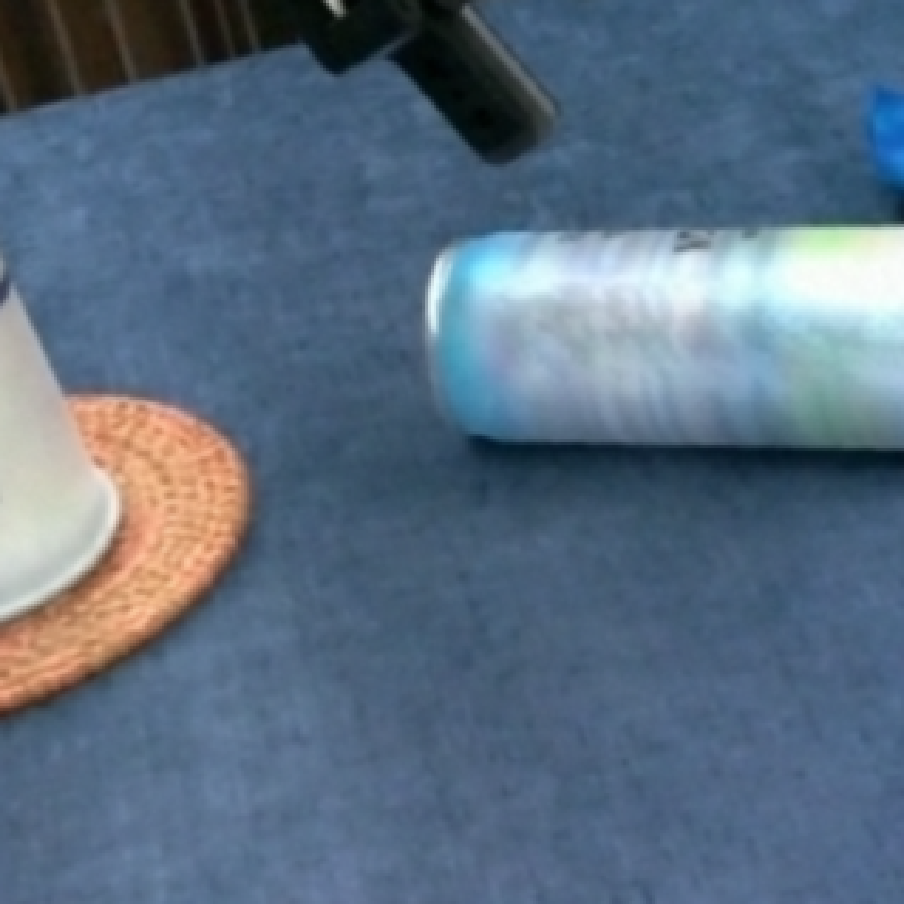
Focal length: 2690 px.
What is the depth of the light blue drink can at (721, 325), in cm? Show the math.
Physical size ≈ 5.5 cm
Edge pixels: (721, 229), (721, 444)
Size in the image = 444 - 229 = 215 px
Depth = focal length * physical size / size in the image = 2690 * 5.5 / 215 = 68.8 cm
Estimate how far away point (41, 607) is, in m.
0.709
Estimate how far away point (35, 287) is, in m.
0.898
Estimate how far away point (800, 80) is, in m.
0.901
